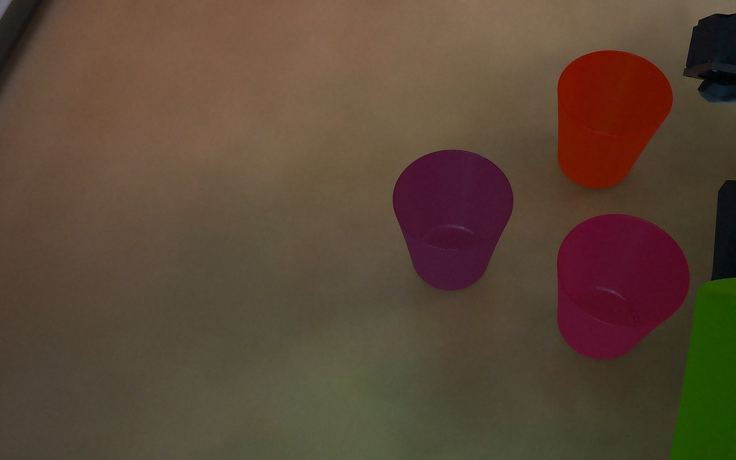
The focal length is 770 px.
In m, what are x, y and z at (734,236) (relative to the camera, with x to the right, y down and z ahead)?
(0.174, 0.003, 0.368)

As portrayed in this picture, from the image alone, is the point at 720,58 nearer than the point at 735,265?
Yes

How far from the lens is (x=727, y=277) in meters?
0.369

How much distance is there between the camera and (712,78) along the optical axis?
0.322 metres

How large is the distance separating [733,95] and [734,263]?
0.297ft

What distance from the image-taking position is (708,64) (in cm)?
31.6

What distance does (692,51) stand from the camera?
331 millimetres

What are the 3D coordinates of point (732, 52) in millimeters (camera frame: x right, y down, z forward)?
(147, -72, 313)

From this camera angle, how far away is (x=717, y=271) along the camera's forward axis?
371 millimetres

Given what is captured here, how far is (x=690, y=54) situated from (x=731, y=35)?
2.2 cm

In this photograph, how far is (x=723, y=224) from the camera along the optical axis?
1.228 feet

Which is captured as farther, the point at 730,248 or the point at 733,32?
the point at 730,248

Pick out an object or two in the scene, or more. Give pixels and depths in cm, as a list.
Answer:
- purple cup [448, 252]: 49.1 cm
- pink cup [636, 266]: 52.2 cm

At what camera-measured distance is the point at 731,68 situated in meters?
0.313

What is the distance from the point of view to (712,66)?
312 mm
